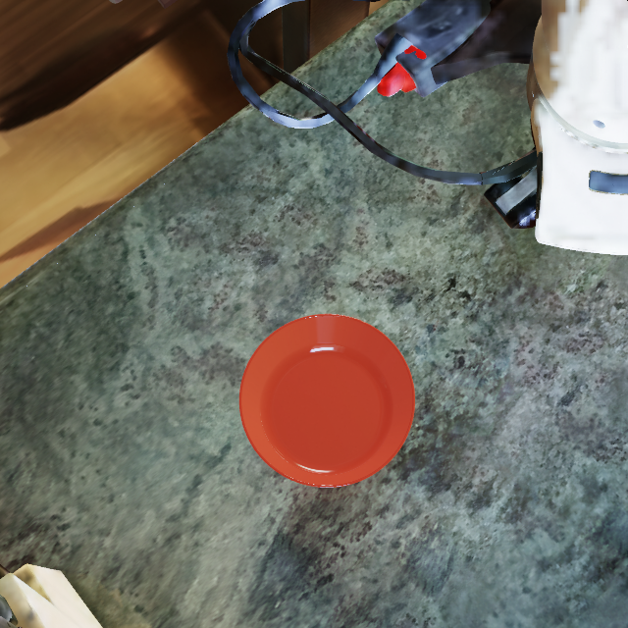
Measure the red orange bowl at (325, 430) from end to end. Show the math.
True span ~ 12.0 cm
Edge pixels: (239, 400), (415, 400)
Span in the image = 415 - 239 = 176 px
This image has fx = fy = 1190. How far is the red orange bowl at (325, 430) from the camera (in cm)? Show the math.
Distance from the camera = focal length * true span / span in the image = 1190 * 12.0 / 176 = 81.1 cm
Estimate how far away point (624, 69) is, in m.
0.469
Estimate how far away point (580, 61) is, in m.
0.486
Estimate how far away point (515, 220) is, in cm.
68.1
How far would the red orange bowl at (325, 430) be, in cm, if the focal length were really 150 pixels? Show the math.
Distance from the camera = focal length * true span / span in the image = 150 * 12.0 / 176 = 10.2 cm
